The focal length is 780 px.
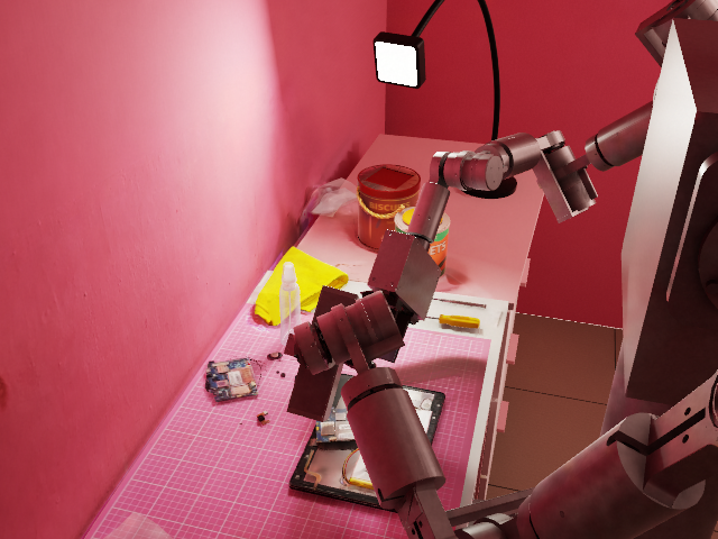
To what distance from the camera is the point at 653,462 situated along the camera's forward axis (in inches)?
19.46

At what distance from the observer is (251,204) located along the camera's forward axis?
142.9 centimetres

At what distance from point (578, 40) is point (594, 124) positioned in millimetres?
249

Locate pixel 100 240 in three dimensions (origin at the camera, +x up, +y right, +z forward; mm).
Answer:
(35, -312, 945)

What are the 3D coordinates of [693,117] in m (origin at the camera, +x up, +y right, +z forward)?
(0.119, 0.261, 0.611)

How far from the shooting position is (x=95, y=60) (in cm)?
88.4

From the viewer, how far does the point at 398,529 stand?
39.29 inches

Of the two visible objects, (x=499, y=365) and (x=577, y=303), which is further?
(x=577, y=303)

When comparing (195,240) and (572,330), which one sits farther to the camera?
(572,330)

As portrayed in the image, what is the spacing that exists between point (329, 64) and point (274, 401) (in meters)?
0.90

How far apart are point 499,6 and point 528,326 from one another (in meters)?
1.04

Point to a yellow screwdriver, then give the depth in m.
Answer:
(470,322), 1.349 m

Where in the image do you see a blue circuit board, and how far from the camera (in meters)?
(222, 377), 1.236 meters

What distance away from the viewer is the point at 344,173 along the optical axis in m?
2.06

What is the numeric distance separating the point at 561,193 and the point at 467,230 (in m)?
0.41

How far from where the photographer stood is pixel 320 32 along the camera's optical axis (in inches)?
66.81

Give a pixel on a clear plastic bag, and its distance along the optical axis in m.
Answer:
(333,200), 1.718 m

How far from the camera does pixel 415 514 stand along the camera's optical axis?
662 millimetres

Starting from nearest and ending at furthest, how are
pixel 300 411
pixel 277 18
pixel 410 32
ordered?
pixel 300 411 < pixel 277 18 < pixel 410 32

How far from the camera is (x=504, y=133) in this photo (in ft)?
7.79
